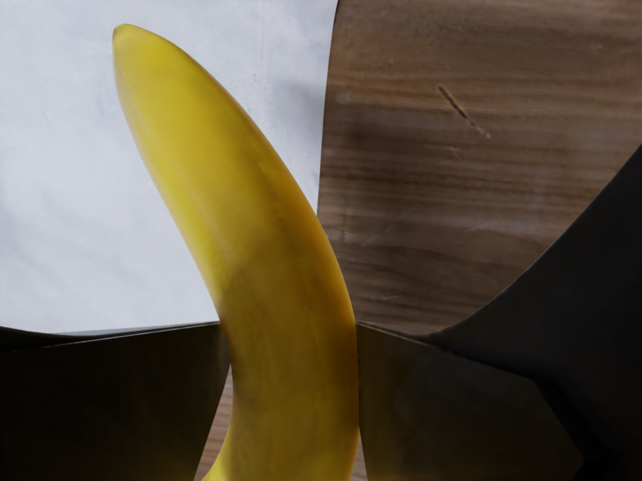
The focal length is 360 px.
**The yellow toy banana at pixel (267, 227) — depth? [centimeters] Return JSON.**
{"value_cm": 8.1}

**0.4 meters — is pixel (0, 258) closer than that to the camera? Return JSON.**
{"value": true}

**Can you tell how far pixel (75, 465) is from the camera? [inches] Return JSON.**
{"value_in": 1.7}

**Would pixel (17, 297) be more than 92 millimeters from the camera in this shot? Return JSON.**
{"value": true}

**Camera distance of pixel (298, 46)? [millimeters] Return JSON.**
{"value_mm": 187}

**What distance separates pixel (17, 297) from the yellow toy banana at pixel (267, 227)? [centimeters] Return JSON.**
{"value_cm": 20.3}

